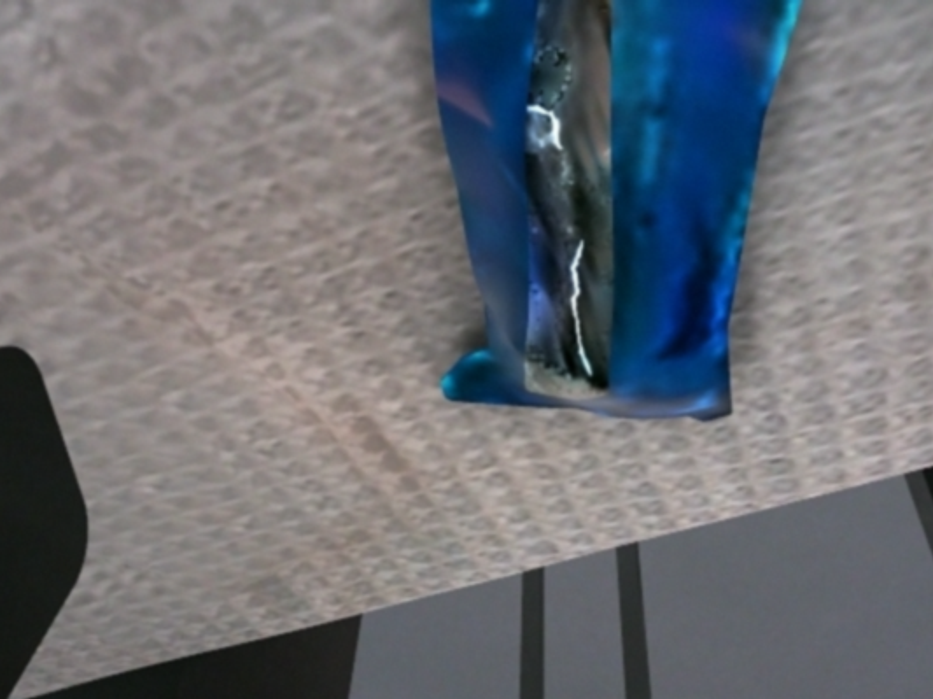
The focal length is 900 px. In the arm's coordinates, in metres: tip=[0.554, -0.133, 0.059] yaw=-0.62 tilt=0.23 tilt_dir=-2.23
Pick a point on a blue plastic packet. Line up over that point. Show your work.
Blue plastic packet: pixel (613, 181)
Spot straight below the gripper: (579, 70)
Gap right in the picture ~ 0.006 m
Gap up in the picture ~ -0.017 m
Picture right, in the arm's axes = (cos(yaw), sin(yaw)) = (cos(-0.62), sin(-0.62)) = (0.814, -0.581)
Picture up, in the arm's axes = (-sin(yaw), cos(yaw)) = (0.581, 0.814)
Move = gap right * picture right + gap up * picture up = 0.006 * (0.814, -0.581) + (-0.017) * (0.581, 0.814) = (-0.005, -0.017) m
Target = tip + move = (0.554, -0.133) + (-0.005, -0.017) = (0.549, -0.150) m
Distance to move = sqrt((-0.005)**2 + (-0.017)**2) = 0.018 m
Lined up to begin with (within 0.02 m)? 0.018 < 0.02, so yes
